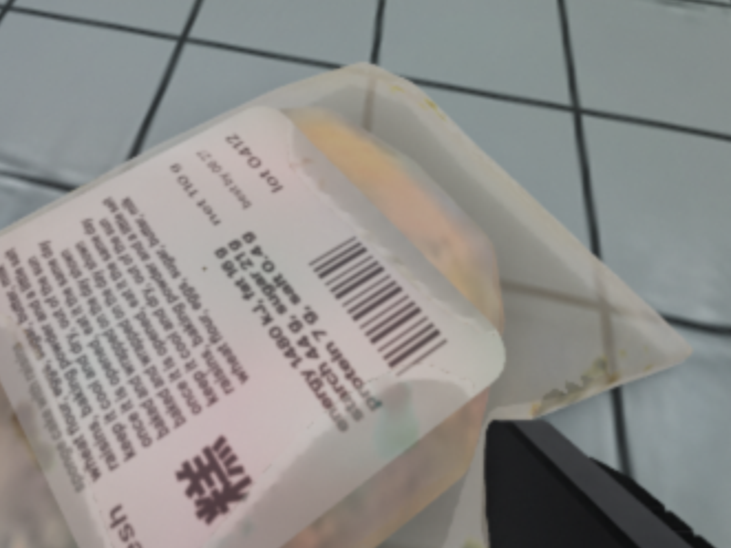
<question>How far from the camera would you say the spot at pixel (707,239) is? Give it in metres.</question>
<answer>0.153</answer>
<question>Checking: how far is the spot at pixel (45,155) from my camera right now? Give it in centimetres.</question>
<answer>12.2</answer>
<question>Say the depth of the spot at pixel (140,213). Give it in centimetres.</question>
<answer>8.8</answer>
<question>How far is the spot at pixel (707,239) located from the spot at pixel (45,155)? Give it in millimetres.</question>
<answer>162</answer>
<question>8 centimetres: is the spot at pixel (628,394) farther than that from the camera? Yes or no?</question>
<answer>Yes</answer>
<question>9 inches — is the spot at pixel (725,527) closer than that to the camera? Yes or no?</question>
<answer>Yes</answer>
